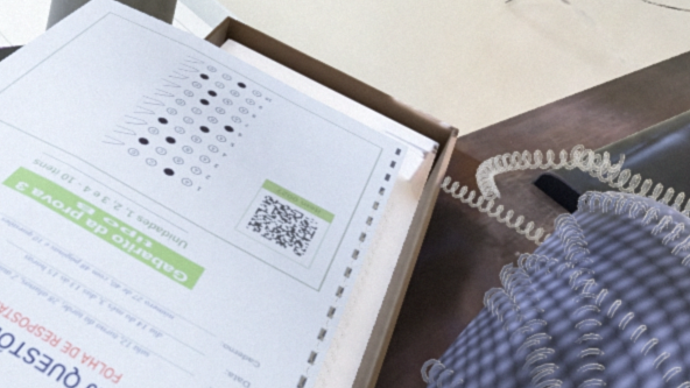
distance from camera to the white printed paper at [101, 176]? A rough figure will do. Estimated at 14 inches.
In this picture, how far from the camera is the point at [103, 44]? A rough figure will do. 18 inches.
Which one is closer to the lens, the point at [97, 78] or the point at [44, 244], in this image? I'd say the point at [44, 244].
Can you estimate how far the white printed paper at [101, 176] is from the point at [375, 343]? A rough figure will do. Just about 6 inches.
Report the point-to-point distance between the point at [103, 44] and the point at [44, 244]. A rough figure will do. 6 inches or so.
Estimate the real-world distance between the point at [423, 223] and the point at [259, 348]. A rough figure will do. 5 inches
